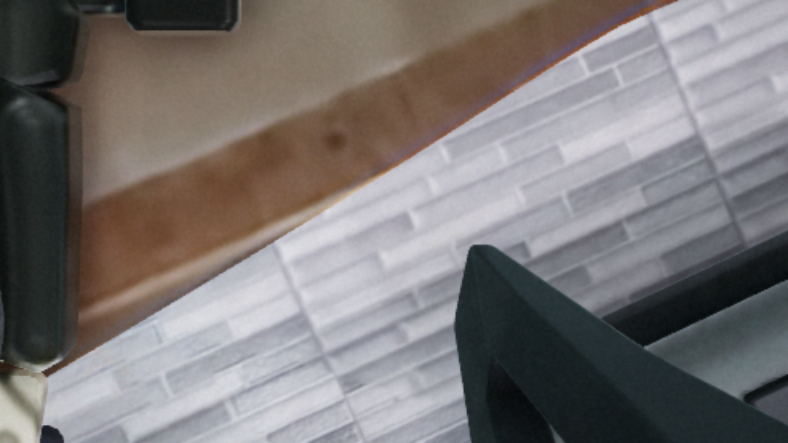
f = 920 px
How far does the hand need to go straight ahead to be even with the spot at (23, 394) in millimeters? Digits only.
36
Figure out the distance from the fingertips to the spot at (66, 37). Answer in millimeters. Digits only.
75
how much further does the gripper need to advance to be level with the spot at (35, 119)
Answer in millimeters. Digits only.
59
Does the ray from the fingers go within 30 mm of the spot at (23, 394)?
No.
